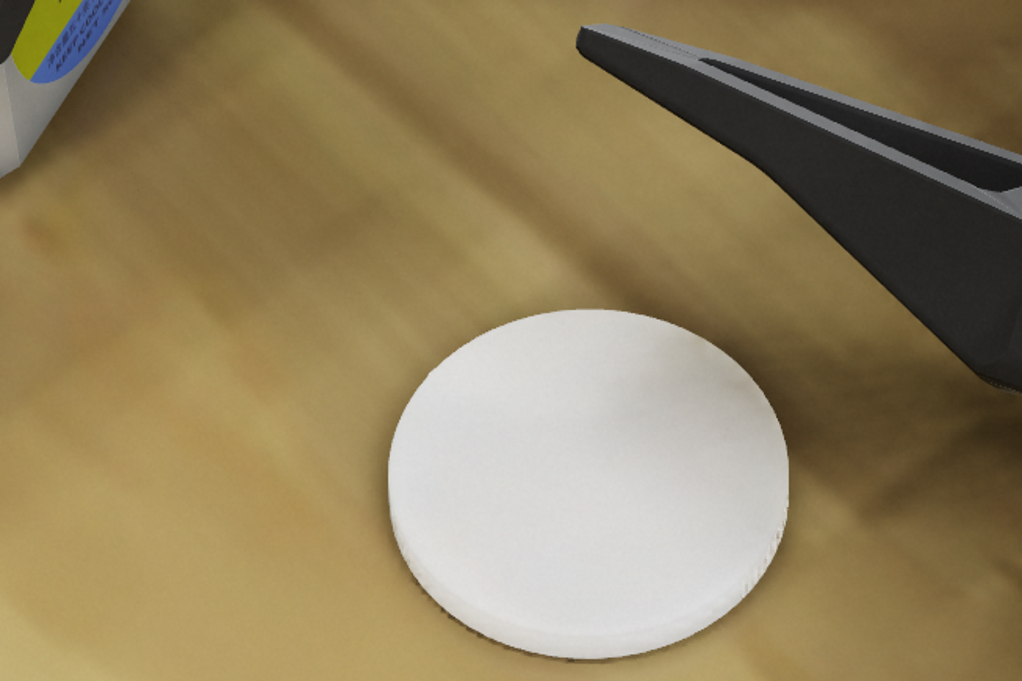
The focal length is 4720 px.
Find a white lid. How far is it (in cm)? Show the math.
Pixel: (659, 520)
Edge pixels: (388, 484), (788, 484)
Span in pixels = 788 - 388 = 400 px
True span ≈ 5.4 cm
Distance = focal length * true span / span in pixels = 4720 * 5.4 / 400 = 63.7 cm
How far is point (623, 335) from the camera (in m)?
0.66
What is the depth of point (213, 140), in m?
0.69
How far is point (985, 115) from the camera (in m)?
0.69
